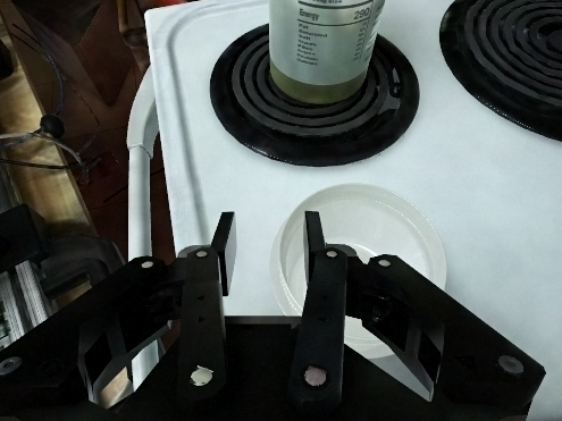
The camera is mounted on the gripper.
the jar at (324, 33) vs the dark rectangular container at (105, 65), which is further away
the dark rectangular container
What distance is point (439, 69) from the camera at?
348 millimeters
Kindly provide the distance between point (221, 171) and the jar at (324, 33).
128 millimeters
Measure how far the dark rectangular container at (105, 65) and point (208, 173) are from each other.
1395 millimeters
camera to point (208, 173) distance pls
295 millimeters
